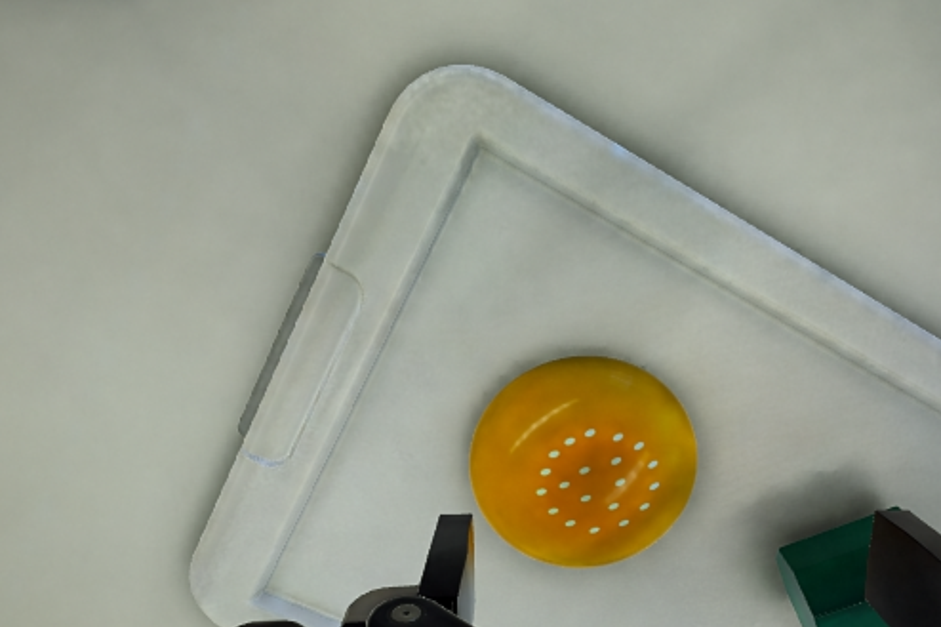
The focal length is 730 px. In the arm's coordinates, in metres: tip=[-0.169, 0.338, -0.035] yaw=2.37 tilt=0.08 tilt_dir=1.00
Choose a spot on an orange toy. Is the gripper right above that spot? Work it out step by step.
Orange toy: pixel (587, 483)
Where the gripper would land: (630, 449)
Gap right in the image: about -0.012 m
Gap up in the image: about -0.010 m
Image right, in the arm's axes = (cos(yaw), sin(yaw)) = (cos(2.37), sin(2.37)) = (-0.717, 0.697)
Image up, in the arm's axes = (-sin(yaw), cos(yaw)) = (-0.697, -0.717)
Move = gap right * image right + gap up * image up = -0.012 * (-0.717, 0.697) + (-0.010) * (-0.697, -0.717) = (0.016, -0.001) m
Goal = tip + move = (-0.169, 0.338) + (0.016, -0.001) = (-0.153, 0.337) m
Distance to move = sqrt(0.016^2 + (-0.001)^2) = 0.016 m
Lined up (within 0.02 m)? 0.016 < 0.02, so yes
